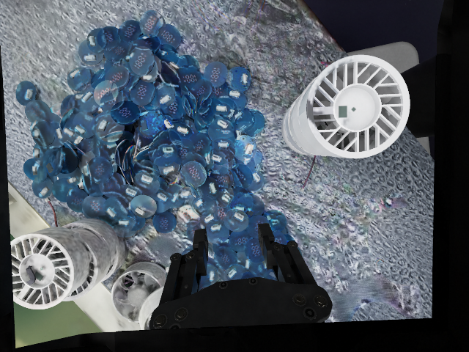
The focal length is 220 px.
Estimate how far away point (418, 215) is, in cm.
30.3
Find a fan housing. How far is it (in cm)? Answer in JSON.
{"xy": [349, 81], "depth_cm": 18.2}
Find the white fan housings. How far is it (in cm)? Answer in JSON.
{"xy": [296, 108], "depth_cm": 20.3}
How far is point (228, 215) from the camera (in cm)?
29.7
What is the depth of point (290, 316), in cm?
10.6
